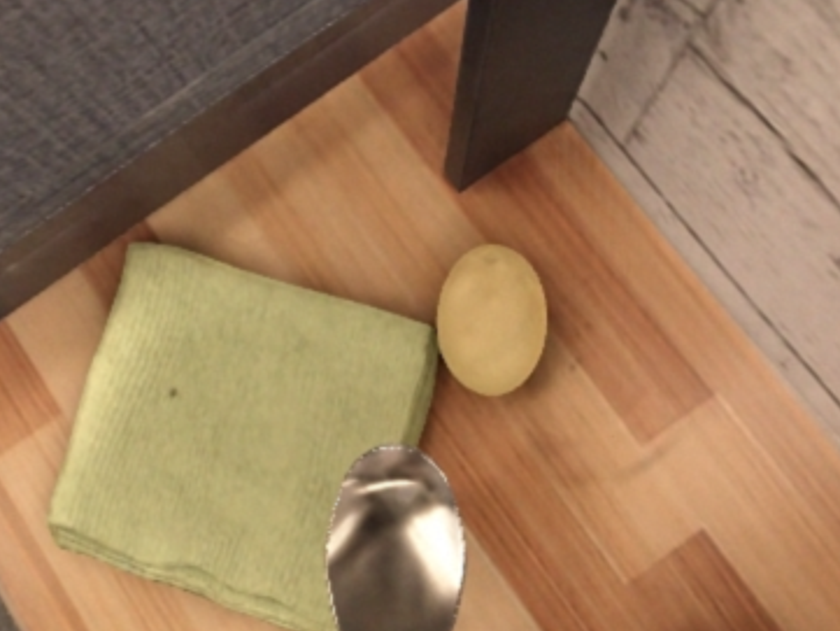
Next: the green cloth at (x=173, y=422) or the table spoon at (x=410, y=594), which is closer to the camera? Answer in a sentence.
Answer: The nearer one is the table spoon.
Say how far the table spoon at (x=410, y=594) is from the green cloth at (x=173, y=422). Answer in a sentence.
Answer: It's about 10.4 centimetres.
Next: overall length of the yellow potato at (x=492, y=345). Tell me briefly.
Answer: About 4.6 centimetres, I think.
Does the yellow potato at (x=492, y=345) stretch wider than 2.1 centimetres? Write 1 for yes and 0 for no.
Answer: 1
